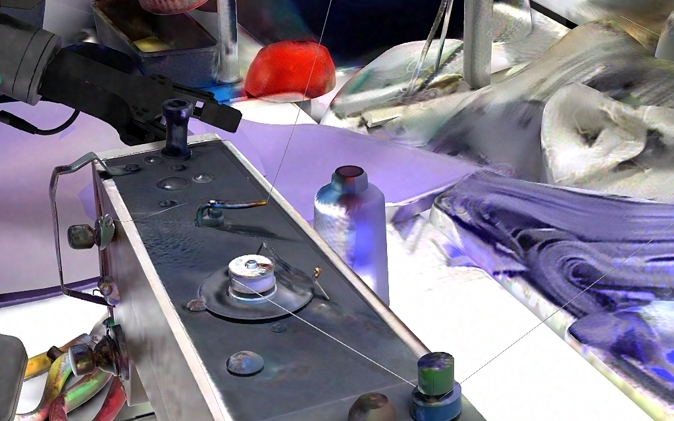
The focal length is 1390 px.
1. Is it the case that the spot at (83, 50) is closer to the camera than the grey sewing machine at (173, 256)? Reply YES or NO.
NO
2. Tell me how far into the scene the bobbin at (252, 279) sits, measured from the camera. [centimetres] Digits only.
65
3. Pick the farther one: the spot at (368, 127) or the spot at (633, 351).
spot at (368, 127)
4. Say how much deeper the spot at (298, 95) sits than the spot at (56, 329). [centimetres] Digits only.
41
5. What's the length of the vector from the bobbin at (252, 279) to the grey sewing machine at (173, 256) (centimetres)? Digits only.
7
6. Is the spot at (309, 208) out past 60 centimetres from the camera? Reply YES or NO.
YES
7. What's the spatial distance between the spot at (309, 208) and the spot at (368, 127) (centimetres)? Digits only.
30
